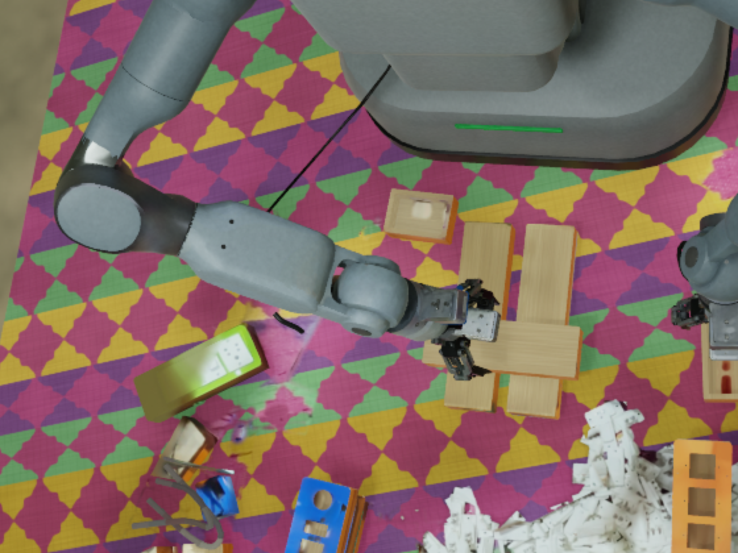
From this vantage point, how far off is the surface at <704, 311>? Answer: about 1.53 meters
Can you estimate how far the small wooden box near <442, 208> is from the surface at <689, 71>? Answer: about 0.49 meters
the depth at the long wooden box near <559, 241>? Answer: about 1.75 meters
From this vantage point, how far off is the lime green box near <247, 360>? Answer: about 1.86 meters
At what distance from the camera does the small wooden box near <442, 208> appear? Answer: about 1.86 meters
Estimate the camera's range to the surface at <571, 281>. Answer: about 1.75 meters
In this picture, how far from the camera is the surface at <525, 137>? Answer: about 1.65 meters
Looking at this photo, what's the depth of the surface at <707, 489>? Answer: about 1.59 meters
